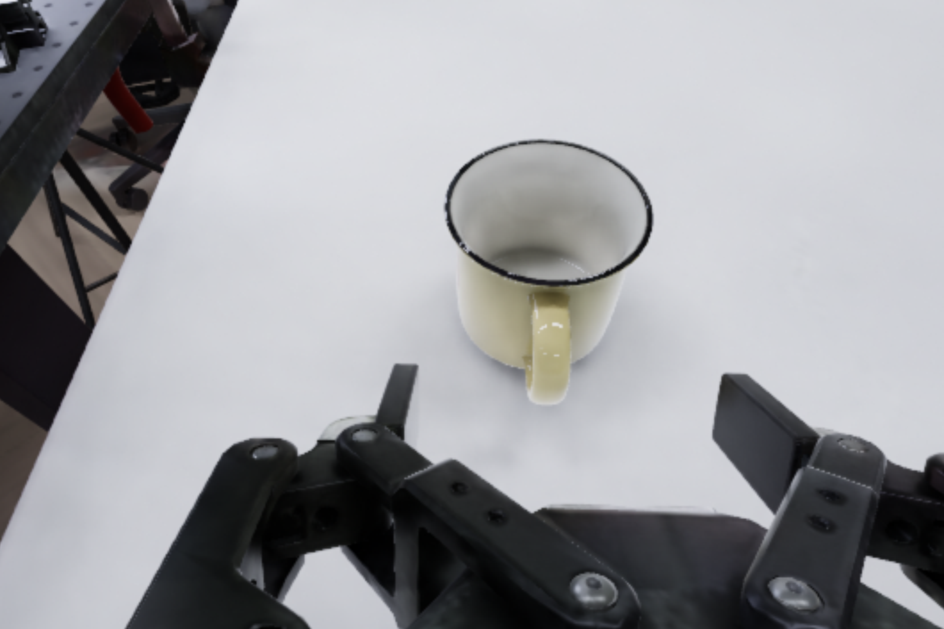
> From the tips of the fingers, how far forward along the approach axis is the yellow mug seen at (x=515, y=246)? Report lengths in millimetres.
172 millimetres
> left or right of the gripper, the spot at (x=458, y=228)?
Left
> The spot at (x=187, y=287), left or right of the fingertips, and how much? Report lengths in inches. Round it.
Left 8 inches
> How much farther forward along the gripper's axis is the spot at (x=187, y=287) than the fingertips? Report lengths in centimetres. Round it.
16 centimetres
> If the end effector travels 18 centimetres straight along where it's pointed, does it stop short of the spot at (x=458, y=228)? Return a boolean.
False
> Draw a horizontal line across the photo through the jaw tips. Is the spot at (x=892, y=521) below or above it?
Below
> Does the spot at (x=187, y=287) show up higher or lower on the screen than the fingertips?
Higher
